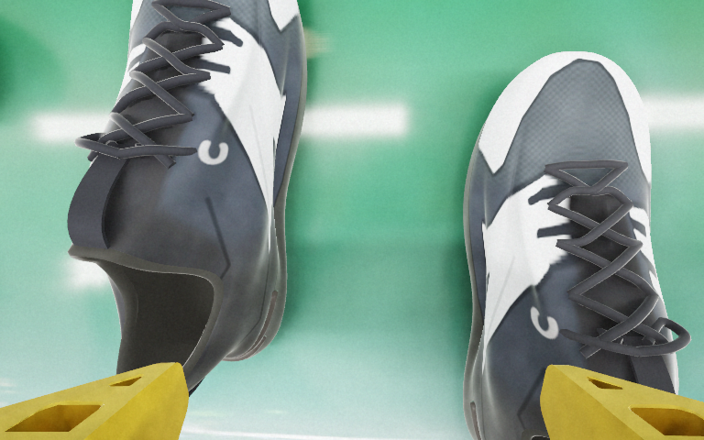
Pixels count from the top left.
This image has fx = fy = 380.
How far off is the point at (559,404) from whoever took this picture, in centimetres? 8.6
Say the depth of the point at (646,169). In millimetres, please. 161
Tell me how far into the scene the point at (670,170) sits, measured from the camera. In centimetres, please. 19.9
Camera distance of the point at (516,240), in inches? 6.2
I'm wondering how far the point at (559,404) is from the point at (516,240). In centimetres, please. 8.1
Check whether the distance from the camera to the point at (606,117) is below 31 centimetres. Yes.
